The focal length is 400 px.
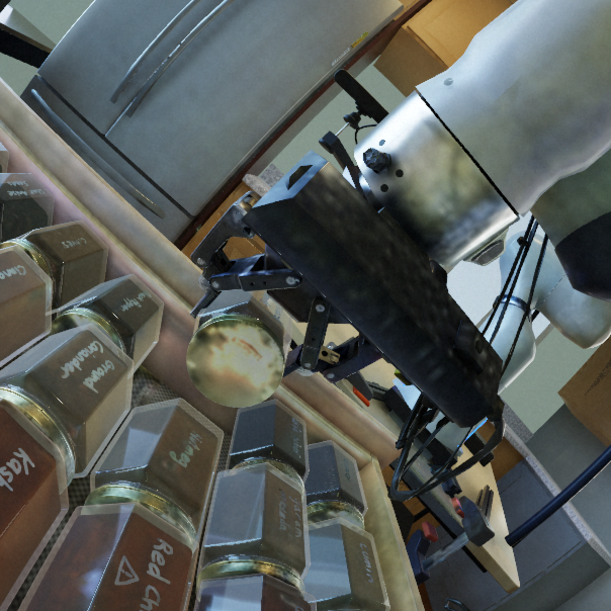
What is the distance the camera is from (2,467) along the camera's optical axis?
0.117 m

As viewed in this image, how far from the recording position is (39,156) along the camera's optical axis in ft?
1.039

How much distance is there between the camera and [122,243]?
1.137ft

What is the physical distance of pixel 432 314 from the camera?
149 millimetres

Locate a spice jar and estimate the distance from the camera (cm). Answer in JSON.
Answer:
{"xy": [63, 255], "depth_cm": 26.2}

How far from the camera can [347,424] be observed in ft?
1.350

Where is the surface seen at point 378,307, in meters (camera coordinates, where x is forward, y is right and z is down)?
(0.139, 0.026, 0.001)

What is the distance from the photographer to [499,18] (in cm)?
13.7

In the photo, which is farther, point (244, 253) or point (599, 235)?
point (244, 253)

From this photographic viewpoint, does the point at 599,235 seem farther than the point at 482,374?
Yes

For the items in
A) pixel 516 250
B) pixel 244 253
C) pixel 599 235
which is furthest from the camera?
pixel 244 253

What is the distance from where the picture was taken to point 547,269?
0.571m

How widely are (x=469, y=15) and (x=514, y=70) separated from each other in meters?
1.753

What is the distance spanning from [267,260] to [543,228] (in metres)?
0.188

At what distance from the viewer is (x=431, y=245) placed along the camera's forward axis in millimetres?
179

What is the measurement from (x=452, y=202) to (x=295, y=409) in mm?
278

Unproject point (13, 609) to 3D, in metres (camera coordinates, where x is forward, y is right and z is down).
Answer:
(0.112, -0.137, 0.147)

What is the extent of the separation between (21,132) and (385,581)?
544 mm
